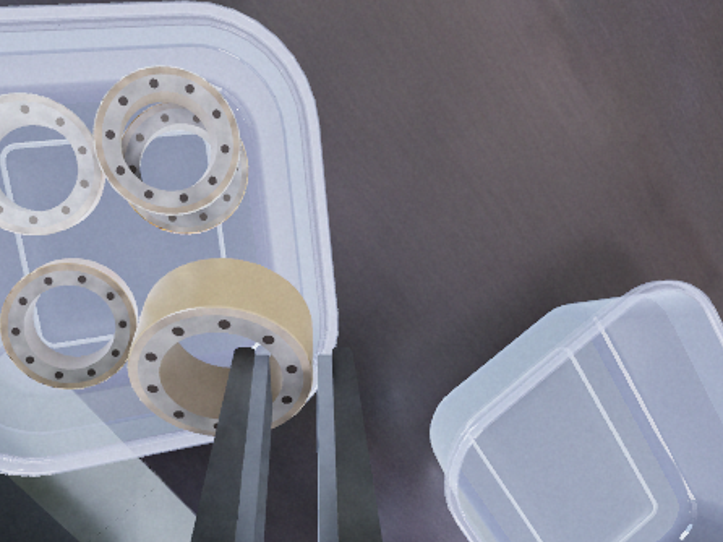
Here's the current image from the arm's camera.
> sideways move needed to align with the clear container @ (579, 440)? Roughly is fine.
Just about 13 centimetres to the right.
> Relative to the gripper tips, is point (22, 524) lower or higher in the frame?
Point (22, 524) is lower in the frame.
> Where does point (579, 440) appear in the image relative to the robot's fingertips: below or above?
In the image, point (579, 440) is below the robot's fingertips.
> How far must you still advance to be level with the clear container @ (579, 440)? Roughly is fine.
Close to 8 centimetres.
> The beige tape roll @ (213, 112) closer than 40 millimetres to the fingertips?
no
